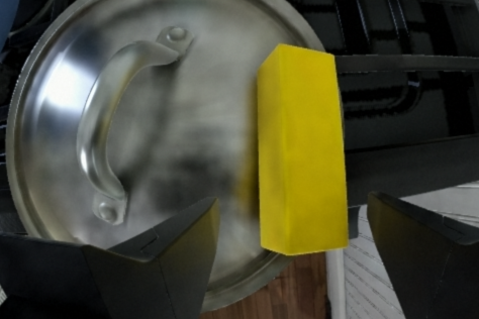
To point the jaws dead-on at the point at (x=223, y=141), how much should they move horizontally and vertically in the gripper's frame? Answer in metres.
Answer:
It's 0.030 m left and 0.018 m up.
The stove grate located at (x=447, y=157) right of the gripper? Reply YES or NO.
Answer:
YES
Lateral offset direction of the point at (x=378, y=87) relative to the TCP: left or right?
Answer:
Looks like right.
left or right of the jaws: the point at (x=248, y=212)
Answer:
Looks like left.
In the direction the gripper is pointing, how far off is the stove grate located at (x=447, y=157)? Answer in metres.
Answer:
About 0.047 m.
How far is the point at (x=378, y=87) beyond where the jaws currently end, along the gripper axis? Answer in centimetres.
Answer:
Close to 10.2 cm.
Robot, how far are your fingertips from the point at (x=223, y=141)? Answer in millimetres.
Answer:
Distance is 45 mm.
